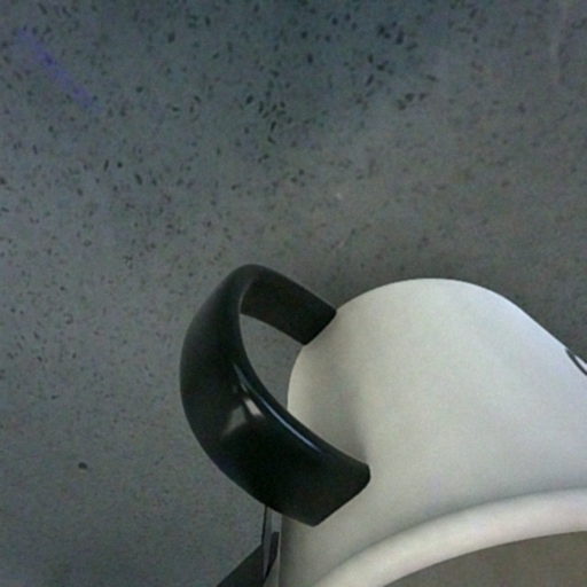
point (420, 194) z-depth ... 0.15 metres
camera range to point (464, 40) ... 0.13 metres
camera-nearest of point (427, 46) and point (382, 376) ... Point (382, 376)
point (289, 148) depth (from camera) ... 0.14 metres
depth to point (140, 212) ... 0.15 metres
point (502, 260) z distance from camera ... 0.16 metres
real distance point (420, 194) to point (289, 148) ... 0.05 metres
